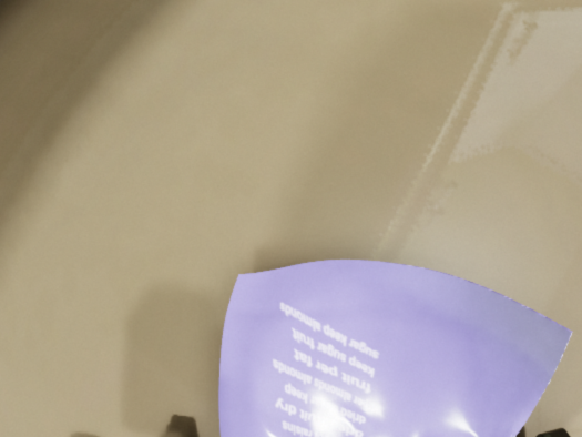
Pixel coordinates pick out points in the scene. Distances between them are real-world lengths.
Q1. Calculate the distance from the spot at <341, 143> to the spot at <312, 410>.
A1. 74 mm

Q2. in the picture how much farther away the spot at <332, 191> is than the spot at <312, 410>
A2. 35 mm

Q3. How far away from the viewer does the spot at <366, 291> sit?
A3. 79 mm

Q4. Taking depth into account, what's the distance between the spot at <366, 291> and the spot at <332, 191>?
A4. 37 mm

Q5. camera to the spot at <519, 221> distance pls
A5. 97 mm

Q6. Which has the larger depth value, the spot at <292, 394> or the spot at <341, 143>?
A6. the spot at <341, 143>

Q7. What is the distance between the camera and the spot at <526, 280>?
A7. 93 mm

